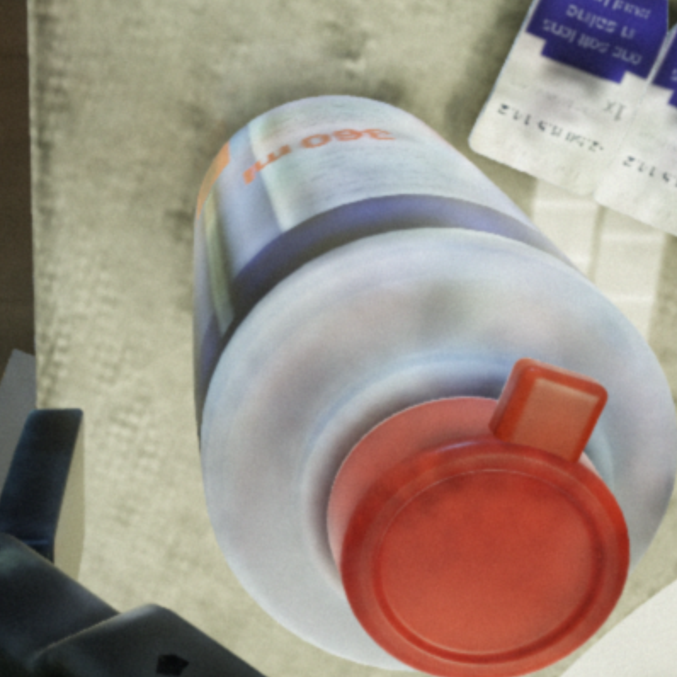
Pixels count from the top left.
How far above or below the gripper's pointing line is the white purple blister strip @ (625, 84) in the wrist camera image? up 1.5 inches
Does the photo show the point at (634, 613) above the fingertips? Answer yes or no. no
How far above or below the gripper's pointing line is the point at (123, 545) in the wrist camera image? down 3.1 inches
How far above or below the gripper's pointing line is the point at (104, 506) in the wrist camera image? down 2.7 inches
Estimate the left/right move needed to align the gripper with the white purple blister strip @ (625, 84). right 2.5 inches
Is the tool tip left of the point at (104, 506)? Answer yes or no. no
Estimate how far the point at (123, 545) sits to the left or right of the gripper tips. left 1.7 inches
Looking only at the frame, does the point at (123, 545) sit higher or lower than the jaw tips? lower
